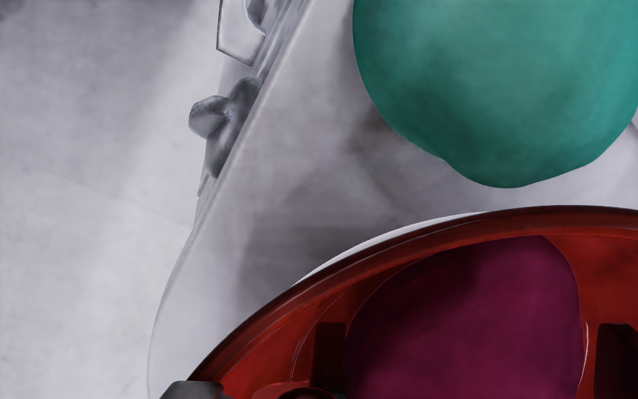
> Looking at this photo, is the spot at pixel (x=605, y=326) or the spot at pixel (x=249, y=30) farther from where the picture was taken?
the spot at pixel (x=249, y=30)
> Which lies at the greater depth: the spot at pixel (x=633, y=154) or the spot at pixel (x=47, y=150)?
the spot at pixel (x=47, y=150)
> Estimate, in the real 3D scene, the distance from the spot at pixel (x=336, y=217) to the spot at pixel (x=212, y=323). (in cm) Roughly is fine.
5 cm
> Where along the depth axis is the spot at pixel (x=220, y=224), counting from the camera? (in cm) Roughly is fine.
19 cm
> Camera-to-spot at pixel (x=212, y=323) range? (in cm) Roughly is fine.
21 cm
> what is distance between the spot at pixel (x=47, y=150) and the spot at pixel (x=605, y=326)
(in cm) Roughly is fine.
58 cm
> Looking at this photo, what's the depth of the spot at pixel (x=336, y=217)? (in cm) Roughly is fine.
19 cm
